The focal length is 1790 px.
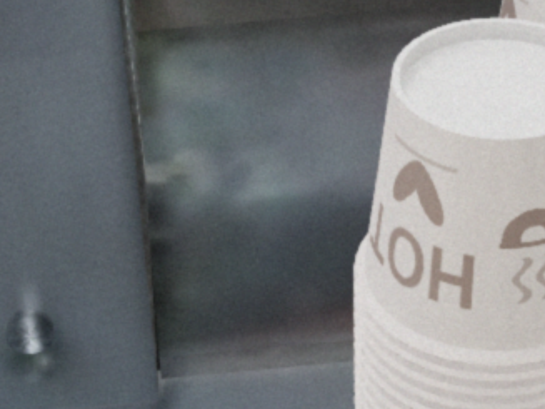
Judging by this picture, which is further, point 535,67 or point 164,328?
point 164,328

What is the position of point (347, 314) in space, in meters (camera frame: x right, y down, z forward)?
(0.018, 0.027, 0.433)

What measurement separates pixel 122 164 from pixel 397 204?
0.094m

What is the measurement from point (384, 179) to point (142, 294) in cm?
11.1

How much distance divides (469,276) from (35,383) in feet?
0.487

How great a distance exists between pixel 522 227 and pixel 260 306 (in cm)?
15.5

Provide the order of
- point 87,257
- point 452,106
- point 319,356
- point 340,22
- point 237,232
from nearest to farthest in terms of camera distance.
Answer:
point 452,106
point 87,257
point 319,356
point 237,232
point 340,22

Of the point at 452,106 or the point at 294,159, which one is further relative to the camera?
the point at 294,159

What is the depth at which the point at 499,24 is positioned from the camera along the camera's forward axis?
30.7 centimetres

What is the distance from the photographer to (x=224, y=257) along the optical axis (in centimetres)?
45.1

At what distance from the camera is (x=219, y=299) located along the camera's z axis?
43.9cm

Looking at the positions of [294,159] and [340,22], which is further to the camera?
[340,22]

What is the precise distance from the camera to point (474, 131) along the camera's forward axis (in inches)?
11.36

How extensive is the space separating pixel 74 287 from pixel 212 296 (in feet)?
0.175

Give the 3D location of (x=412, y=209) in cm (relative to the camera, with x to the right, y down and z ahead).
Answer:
(2.3, 0.1, 29.5)

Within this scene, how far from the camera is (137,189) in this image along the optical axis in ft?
1.248

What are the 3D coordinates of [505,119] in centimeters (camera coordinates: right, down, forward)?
(3.8, -1.4, 29.1)

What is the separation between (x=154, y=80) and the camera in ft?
1.687

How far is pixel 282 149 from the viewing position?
0.486 meters

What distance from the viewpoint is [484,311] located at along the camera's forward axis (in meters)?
0.298

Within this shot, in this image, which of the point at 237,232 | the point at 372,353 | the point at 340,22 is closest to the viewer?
the point at 372,353

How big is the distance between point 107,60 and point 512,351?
10.7 centimetres

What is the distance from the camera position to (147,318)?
403mm
